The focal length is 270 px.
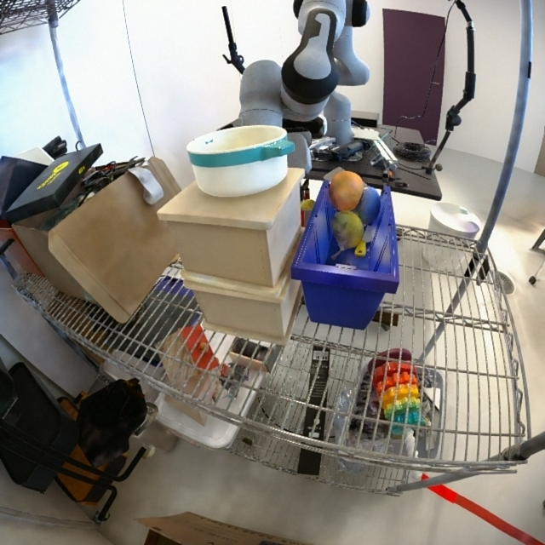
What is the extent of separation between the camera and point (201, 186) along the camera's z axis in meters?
0.313

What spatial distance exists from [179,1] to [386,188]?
169.4 centimetres

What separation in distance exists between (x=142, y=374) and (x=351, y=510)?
0.868 meters

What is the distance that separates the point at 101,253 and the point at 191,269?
22.5cm

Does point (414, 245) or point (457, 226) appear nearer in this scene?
point (457, 226)

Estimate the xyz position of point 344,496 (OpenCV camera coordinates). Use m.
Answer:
(0.254, 0.791, 0.705)

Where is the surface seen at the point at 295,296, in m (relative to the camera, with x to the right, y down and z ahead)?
(0.038, 0.041, 0.457)

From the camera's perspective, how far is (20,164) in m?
0.439

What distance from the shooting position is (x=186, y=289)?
106.4cm

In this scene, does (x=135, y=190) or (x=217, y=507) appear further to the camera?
(x=217, y=507)

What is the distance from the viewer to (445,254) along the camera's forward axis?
1375mm

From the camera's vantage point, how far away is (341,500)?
27.44 inches

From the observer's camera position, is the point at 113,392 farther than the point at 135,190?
Yes

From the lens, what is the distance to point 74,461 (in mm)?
494

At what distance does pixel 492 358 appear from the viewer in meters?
0.992

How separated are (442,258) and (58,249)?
68.39 inches

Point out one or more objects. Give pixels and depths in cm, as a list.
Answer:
- white pot [257,165]: 28.2 cm
- wooden box [233,320]: 41.3 cm
- blue plastic bin [351,290]: 35.2 cm
- orange rounded toy [349,195]: 52.2 cm
- black box [60,177]: 41.2 cm

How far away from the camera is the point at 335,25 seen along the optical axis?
1.195 ft
